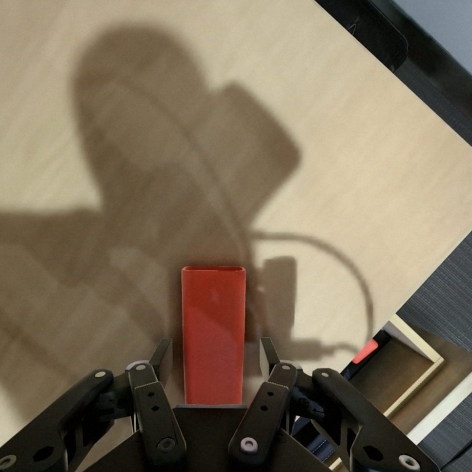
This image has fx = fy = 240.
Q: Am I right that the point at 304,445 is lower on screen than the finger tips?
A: Yes.
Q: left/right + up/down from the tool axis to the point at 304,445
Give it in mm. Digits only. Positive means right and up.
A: 120, -210
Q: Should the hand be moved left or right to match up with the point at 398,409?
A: right
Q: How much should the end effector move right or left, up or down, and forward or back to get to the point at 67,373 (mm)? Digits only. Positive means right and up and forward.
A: -114, -23, 6
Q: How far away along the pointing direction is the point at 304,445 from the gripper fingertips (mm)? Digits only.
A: 147
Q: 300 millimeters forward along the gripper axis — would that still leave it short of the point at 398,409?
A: No.
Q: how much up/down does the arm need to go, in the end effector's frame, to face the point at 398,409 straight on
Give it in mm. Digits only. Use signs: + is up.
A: -150
